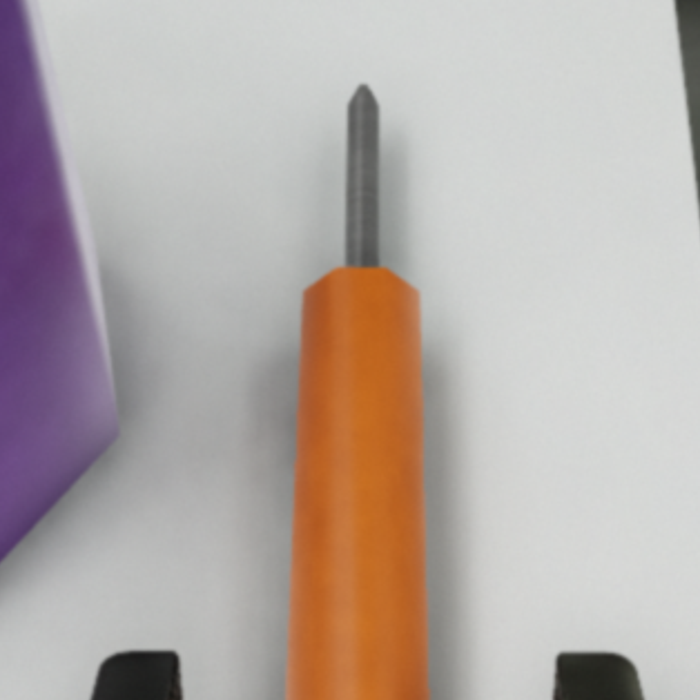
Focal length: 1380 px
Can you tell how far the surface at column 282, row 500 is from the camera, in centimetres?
around 18.2 cm

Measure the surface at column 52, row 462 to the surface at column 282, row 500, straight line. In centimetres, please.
around 3.0 cm

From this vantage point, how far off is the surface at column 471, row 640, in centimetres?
around 16.8 cm

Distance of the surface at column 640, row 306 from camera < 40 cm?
yes

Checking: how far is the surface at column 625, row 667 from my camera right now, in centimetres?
around 13.9 cm

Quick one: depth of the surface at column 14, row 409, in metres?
around 0.164 m

